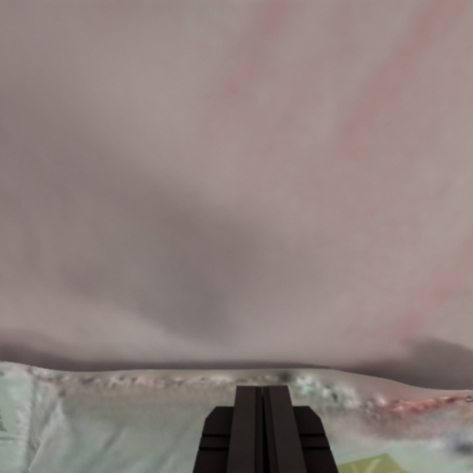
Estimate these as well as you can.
Figure out the three-component gripper-frame offset to the spot at pixel 186,455.

left 25 millimetres, then down 27 millimetres, then forward 26 millimetres

does the tool need to go right to center on the spot at pixel 346,384
Reply YES or NO.

YES

Find the distance between the spot at pixel 346,384 and the camera.

128 millimetres

